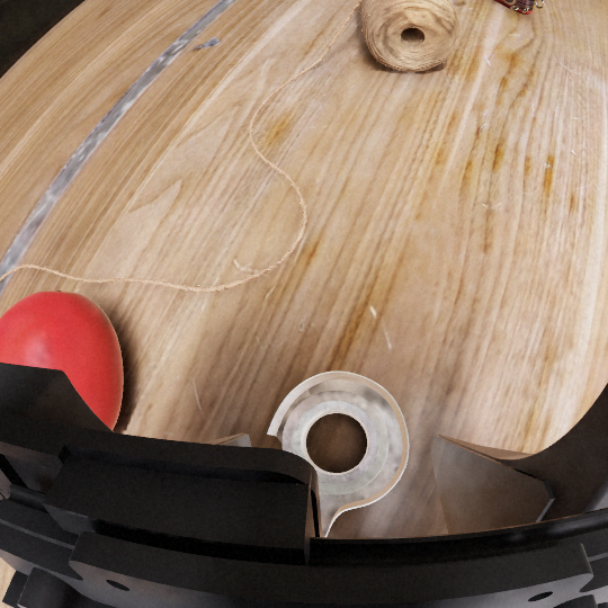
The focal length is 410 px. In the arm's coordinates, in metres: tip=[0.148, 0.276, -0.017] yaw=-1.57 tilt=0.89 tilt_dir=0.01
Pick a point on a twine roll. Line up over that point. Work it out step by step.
Twine roll: pixel (409, 2)
Spot straight below the gripper: (342, 445)
Offset right in the image ≈ 0.044 m
Offset up in the image ≈ 0.250 m
Image right, in the arm's axes = (cos(yaw), sin(yaw)) = (cos(-1.57), sin(-1.57)) = (0.001, -1.000)
Image up, in the arm's axes = (-sin(yaw), cos(yaw)) = (1.000, 0.001)
Move = offset right · image right + offset up · image up = 0.044 · (0.001, -1.000) + 0.250 · (1.000, 0.001) = (0.250, -0.044) m
Target = tip + move = (0.148, 0.276) + (0.250, -0.044) = (0.398, 0.232) m
Length of the move = √(0.250² + (-0.044)²) = 0.254 m
Already lined up (within 0.02 m)? 0.254 ≥ 0.02, so no
